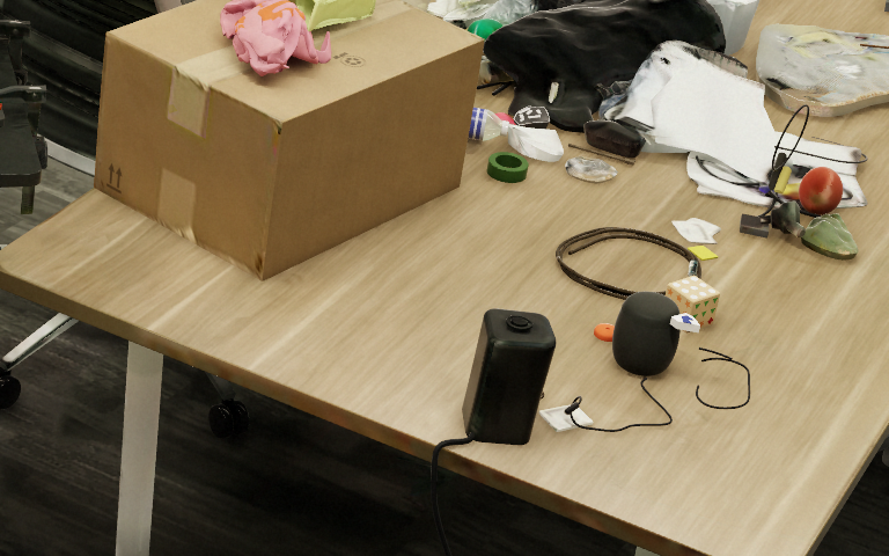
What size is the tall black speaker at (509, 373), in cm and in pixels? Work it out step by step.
True size ≈ 18.0 cm
Edge pixels: (493, 443), (524, 311)
Apparent size = √((524 - 493)² + (443 - 311)²) = 136 px
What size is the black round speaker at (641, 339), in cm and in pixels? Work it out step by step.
True size ≈ 11.9 cm
Edge pixels: (619, 365), (674, 301)
Apparent size = √((674 - 619)² + (365 - 301)²) = 84 px
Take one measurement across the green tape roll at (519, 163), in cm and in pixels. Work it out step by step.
True size ≈ 6.6 cm
Edge pixels: (487, 163), (527, 171)
Apparent size = √((527 - 487)² + (171 - 163)²) = 41 px
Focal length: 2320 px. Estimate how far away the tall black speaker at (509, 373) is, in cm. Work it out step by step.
Distance = focal length · true size / apparent size = 2320 · 18.0 / 136 = 307.1 cm
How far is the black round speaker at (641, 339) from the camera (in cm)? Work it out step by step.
Distance = focal length · true size / apparent size = 2320 · 11.9 / 84 = 328.7 cm
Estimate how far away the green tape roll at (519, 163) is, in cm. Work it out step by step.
Distance = focal length · true size / apparent size = 2320 · 6.6 / 41 = 373.5 cm
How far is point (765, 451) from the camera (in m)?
3.168
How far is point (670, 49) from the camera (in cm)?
402.6
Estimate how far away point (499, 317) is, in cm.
306.3
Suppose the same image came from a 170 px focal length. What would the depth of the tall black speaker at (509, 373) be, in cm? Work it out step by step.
Distance = focal length · true size / apparent size = 170 · 18.0 / 136 = 22.5 cm
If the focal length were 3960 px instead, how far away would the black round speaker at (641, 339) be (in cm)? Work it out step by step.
Distance = focal length · true size / apparent size = 3960 · 11.9 / 84 = 561.0 cm
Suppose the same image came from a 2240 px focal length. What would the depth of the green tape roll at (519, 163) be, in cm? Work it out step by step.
Distance = focal length · true size / apparent size = 2240 · 6.6 / 41 = 360.6 cm
